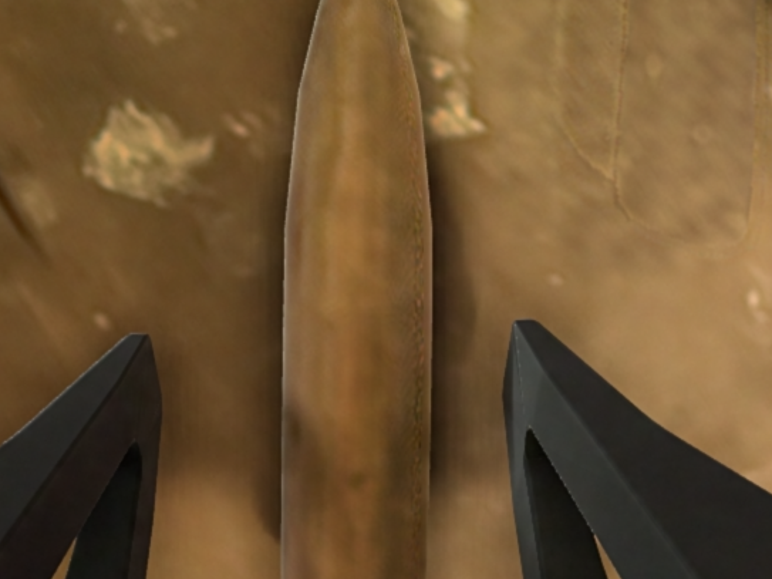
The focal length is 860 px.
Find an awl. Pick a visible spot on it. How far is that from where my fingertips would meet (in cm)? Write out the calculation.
Where the fingertips would meet: pixel (329, 365), depth ~ 11.5 cm
Awl: pixel (344, 556), depth ~ 10.5 cm
Ahead = object depth - fingertip depth = 10.5 - 11.5 = -1.0 cm
Right of the fingertips ~ 0.2 cm
Down from the fingertips ~ 2.4 cm
Distance = sqrt(ahead**2 + right**2 + down**2) = sqrt((-1.0)**2 + 0.2**2 + 2.4**2) = 2.6 cm
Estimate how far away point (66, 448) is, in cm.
7.8
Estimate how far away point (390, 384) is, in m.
0.108
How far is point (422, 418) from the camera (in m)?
0.112
